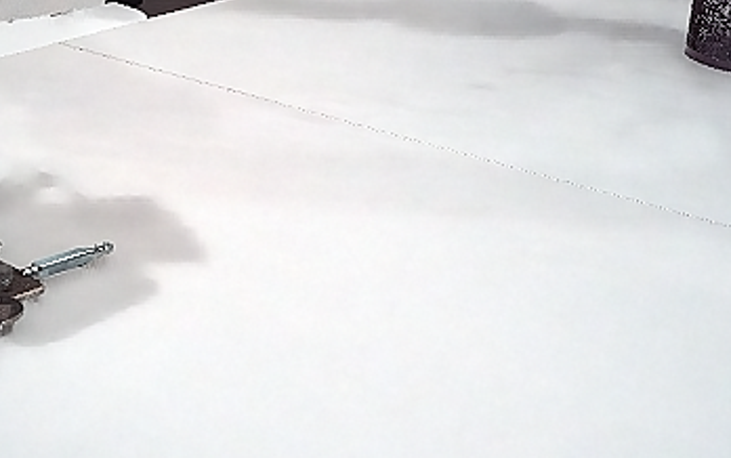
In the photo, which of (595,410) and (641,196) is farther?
(641,196)

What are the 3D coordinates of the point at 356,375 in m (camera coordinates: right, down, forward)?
(-0.003, 0.048, 0.515)

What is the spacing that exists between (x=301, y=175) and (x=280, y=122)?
7.6 cm

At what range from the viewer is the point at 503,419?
50.1cm

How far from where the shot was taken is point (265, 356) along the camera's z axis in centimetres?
51.9

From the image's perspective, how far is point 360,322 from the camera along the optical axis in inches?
21.84

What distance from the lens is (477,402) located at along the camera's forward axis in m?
0.509

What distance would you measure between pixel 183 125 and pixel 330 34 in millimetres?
225

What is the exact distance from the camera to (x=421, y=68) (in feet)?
2.940

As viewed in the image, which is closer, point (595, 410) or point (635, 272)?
point (595, 410)

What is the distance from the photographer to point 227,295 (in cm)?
56.1

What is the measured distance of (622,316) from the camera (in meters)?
0.593

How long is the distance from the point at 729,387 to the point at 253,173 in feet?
0.776

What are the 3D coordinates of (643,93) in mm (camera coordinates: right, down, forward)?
(157, -77, 903)

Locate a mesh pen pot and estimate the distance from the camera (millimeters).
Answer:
(729, 57), 1002 millimeters

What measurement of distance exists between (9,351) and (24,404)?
35 millimetres

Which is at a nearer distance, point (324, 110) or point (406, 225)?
point (406, 225)

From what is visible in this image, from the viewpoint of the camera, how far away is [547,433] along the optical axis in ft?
1.627
